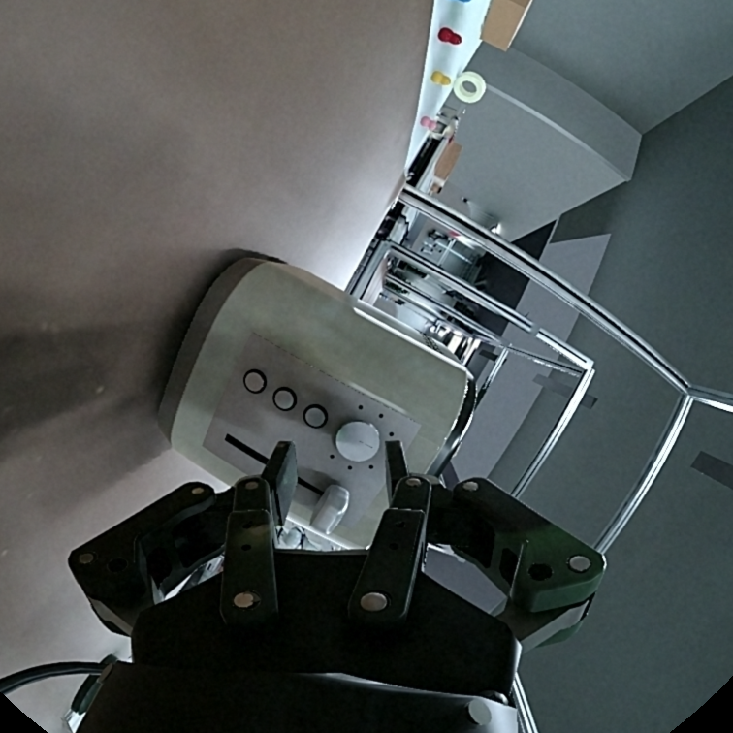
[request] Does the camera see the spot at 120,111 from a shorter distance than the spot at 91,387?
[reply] yes
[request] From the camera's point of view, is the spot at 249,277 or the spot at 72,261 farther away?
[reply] the spot at 249,277
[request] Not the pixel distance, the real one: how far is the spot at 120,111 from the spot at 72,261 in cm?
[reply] roughly 5.4cm
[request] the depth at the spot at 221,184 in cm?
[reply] roughly 15.2cm
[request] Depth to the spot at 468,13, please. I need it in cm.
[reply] roughly 38.7cm
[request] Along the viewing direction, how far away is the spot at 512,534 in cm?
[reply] roughly 8.4cm
